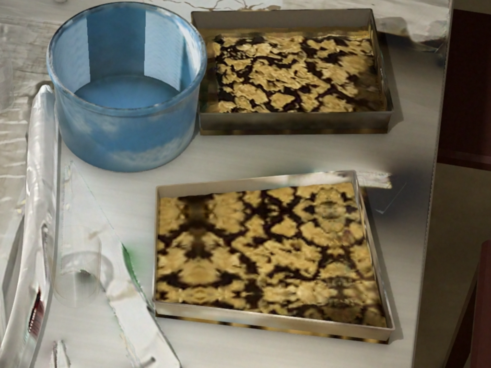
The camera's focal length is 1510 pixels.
I'm wondering how far the rectangular tray seen at (x=266, y=243) is from the blue bucket seen at (x=148, y=57). Answer in m. Round it. Number only.

0.4

Could you tell me the width of the blue bucket seen at (x=148, y=57)? Answer in m. Round it. Number only.

0.2

How far off is the rectangular tray seen at (x=266, y=243) from whoever took this picture? Answer in m. Round it. Number only.

2.3

How far into the scene is the blue bucket seen at (x=148, y=57), counting from the camera? Answer in m. Round it. Number only.

2.5

Grasp planning: width of the rectangular tray seen at (x=266, y=243)? Answer in m. Round it. Number only.

0.3

Determine whether the clear container seen at (x=75, y=280) is wider than 0.04 metres.

yep

